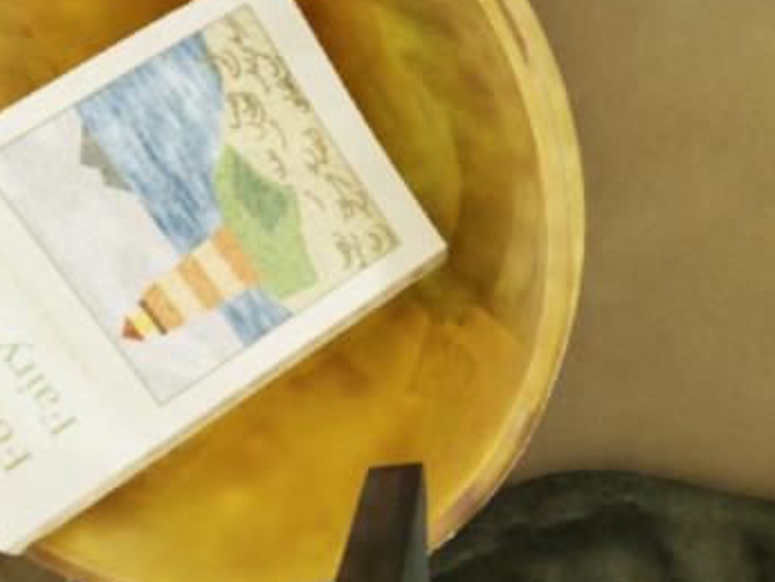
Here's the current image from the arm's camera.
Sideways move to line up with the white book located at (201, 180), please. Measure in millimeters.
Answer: Left by 142 millimeters
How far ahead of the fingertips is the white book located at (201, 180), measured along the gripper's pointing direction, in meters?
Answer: Approximately 0.277 meters
